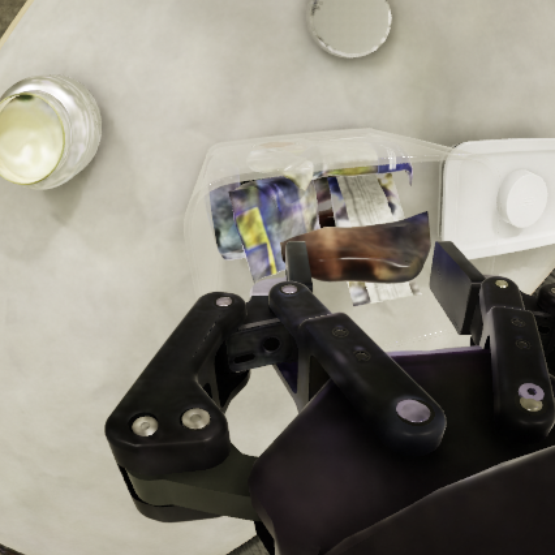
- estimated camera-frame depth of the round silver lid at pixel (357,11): 277 mm
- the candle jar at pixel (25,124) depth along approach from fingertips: 100 mm
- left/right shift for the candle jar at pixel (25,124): Left by 202 mm
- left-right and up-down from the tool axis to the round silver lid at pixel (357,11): Right by 22 mm, up by 119 mm
